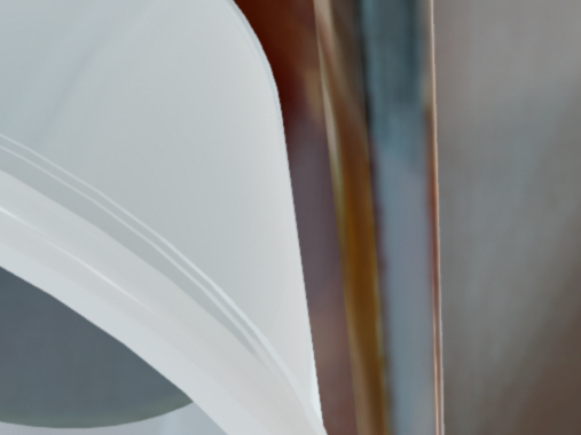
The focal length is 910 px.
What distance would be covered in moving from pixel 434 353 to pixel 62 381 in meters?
0.073

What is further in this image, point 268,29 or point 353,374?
point 353,374

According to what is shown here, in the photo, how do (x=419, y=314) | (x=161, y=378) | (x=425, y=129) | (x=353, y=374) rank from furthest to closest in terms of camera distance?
(x=353, y=374), (x=161, y=378), (x=419, y=314), (x=425, y=129)

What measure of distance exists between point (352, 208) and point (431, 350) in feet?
0.095

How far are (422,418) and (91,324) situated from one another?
0.064 m

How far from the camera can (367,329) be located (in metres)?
0.176

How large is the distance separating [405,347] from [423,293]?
0.013 meters

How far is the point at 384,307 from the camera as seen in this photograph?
0.510 ft

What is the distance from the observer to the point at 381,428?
18.3 centimetres

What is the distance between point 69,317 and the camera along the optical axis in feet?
0.548

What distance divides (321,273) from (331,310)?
11mm

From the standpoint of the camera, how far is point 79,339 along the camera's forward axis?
0.559 ft

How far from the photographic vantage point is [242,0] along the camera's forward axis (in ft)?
0.533

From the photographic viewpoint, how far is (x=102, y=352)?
17.2 cm

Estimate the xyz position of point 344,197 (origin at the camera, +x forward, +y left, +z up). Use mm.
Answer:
(173, -10, 4)

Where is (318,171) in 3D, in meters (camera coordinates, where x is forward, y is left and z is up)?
(0.183, -0.006, 0.009)

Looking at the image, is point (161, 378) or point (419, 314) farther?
point (161, 378)

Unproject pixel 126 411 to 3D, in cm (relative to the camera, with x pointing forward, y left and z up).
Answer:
(18.2, 3.3, -3.9)

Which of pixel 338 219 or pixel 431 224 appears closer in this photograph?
pixel 431 224

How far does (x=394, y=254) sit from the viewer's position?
0.485 feet

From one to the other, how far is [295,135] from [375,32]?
0.179 feet

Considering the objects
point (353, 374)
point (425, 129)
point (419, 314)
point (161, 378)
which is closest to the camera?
point (425, 129)

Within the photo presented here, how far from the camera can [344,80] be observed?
147mm
